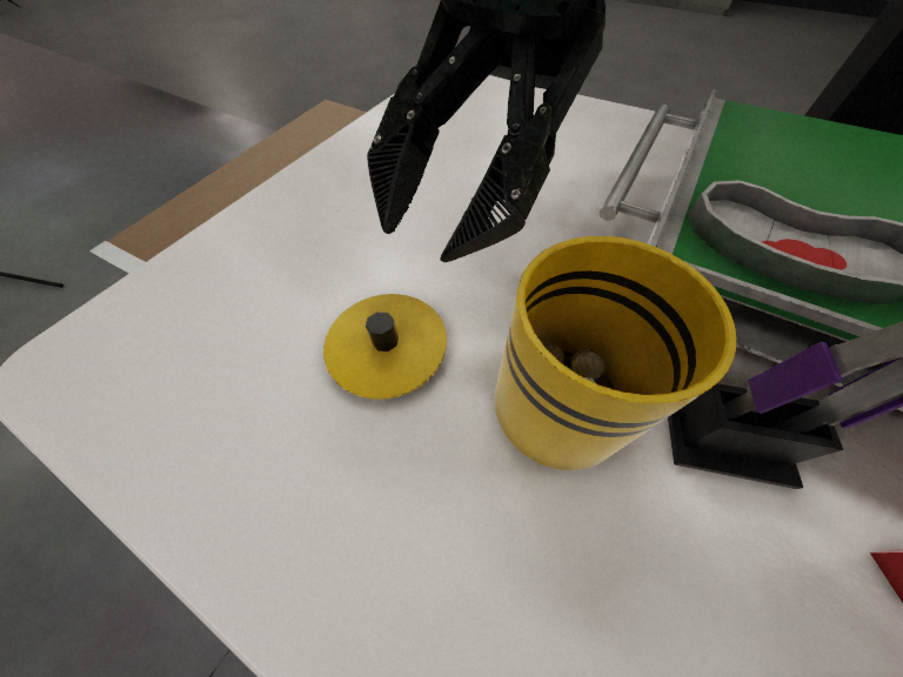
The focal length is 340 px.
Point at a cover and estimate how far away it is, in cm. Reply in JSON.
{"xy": [366, 362], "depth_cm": 23.5}
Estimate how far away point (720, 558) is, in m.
0.177
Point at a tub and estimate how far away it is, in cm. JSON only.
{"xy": [662, 352], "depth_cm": 17.4}
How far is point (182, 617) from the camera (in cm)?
79.3
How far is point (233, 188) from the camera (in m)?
1.671
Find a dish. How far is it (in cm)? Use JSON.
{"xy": [821, 250], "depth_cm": 19.6}
